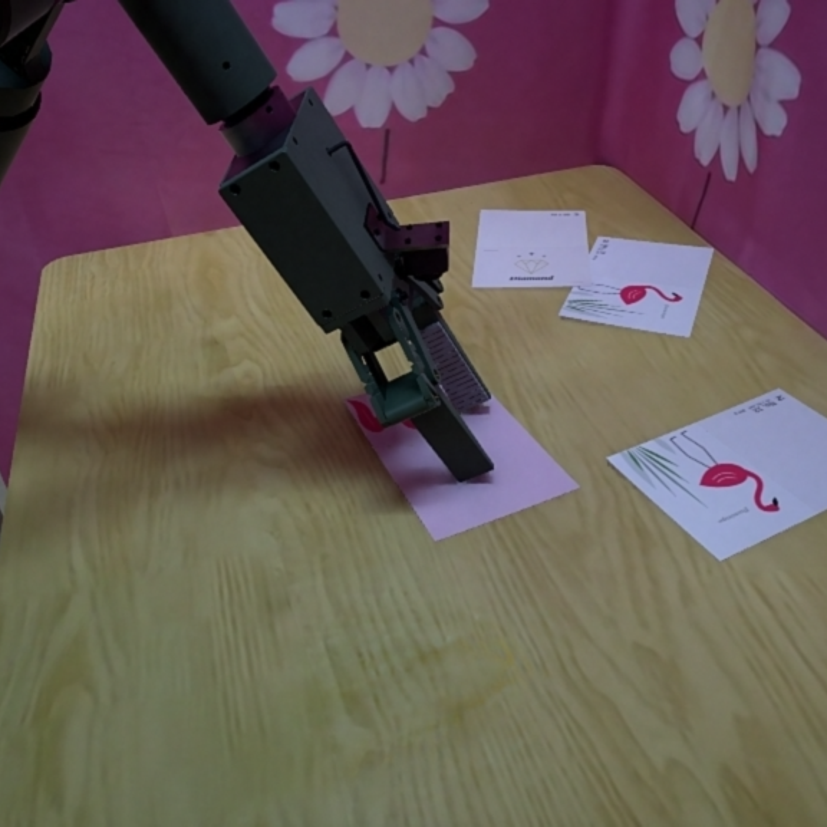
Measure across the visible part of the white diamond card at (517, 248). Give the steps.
Real size ≈ 9.4 cm
Opposite edges: (476, 248), (588, 248)
Size in pixels = 588 - 476 = 112 px
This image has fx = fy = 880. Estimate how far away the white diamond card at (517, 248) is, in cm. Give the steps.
Depth = focal length × real size / size in pixels = 880 × 9.4 / 112 = 73.9 cm
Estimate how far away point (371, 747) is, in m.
0.399
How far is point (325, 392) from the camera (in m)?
0.618
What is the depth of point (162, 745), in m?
0.409
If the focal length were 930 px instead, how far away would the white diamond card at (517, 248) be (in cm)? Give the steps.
Depth = focal length × real size / size in pixels = 930 × 9.4 / 112 = 78.1 cm
